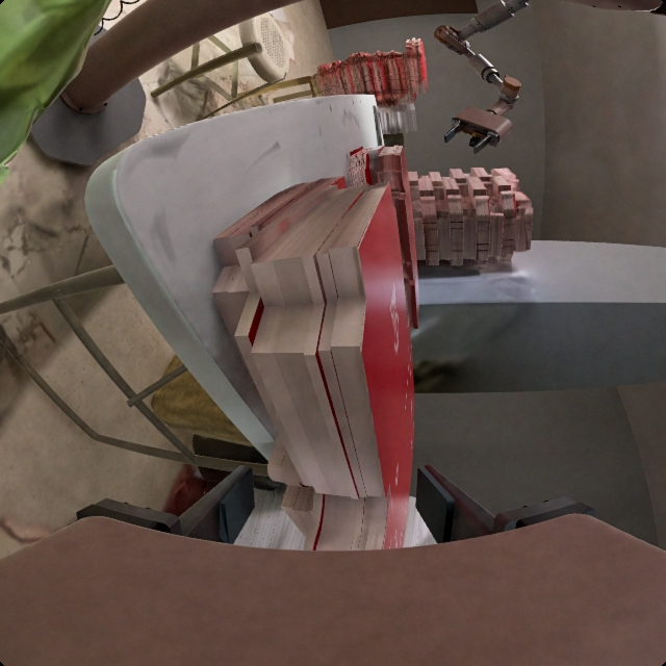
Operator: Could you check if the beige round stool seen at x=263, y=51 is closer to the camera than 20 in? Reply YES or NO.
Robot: NO
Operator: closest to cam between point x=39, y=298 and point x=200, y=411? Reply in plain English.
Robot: Point x=39, y=298 is nearer the lens.
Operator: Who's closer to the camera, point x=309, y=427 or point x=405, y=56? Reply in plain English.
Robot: Point x=309, y=427, I think.
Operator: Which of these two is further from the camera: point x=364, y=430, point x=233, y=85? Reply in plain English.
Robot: I think point x=233, y=85.
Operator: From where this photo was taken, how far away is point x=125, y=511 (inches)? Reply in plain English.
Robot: Somewhere near 2.5 in.
